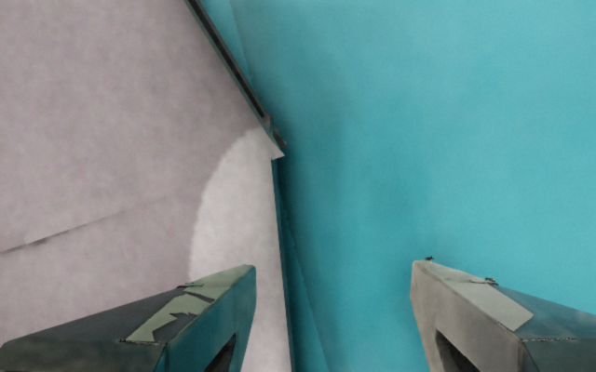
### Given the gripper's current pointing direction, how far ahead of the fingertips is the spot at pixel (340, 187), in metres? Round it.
approximately 0.04 metres

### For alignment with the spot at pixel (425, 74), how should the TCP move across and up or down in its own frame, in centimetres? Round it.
right 3 centimetres, up 4 centimetres

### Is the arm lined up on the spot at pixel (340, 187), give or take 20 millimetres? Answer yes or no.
yes

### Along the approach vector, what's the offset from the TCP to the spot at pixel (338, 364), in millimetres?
approximately 16 millimetres

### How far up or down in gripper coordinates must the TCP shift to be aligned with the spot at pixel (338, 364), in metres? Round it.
down 0.04 metres

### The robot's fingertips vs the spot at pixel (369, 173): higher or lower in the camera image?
lower

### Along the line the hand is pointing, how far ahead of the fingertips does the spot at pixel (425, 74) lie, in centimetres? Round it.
approximately 6 centimetres

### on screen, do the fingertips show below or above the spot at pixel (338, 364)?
above

